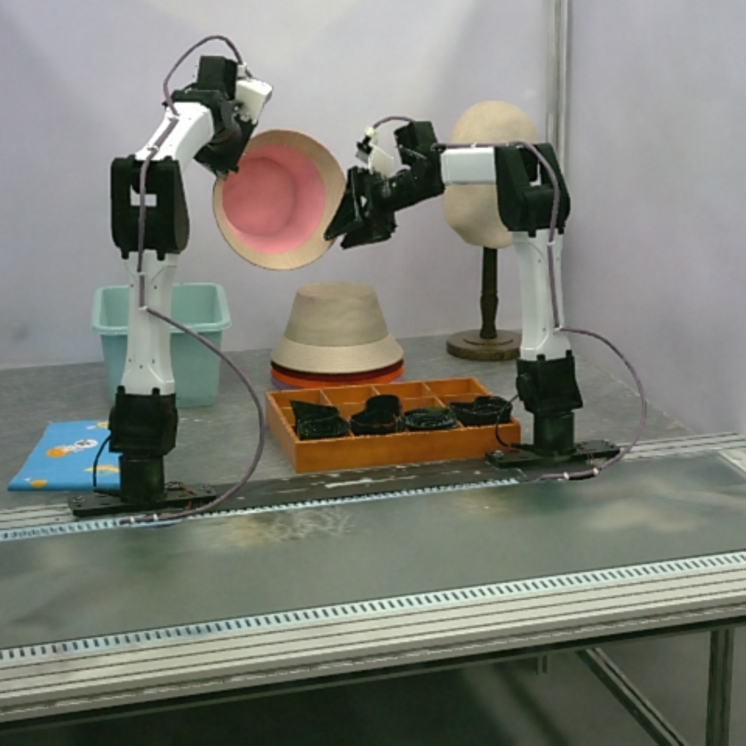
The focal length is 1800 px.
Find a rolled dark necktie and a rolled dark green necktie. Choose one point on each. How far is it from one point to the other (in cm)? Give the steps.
Rolled dark necktie: at (381, 412), depth: about 278.3 cm
Rolled dark green necktie: at (308, 414), depth: about 275.3 cm
Offset in the image plane: about 10.8 cm
Depth offset = 278.3 - 275.3 = 3.0 cm
Total distance = sqrt(offset in the image plane^2 + depth offset^2) = sqrt(10.8^2 + 3.0^2) = 11.2 cm
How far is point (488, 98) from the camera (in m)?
3.427
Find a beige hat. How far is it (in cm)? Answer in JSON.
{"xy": [336, 342], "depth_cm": 305.9}
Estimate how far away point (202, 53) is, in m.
3.202
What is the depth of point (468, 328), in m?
3.543
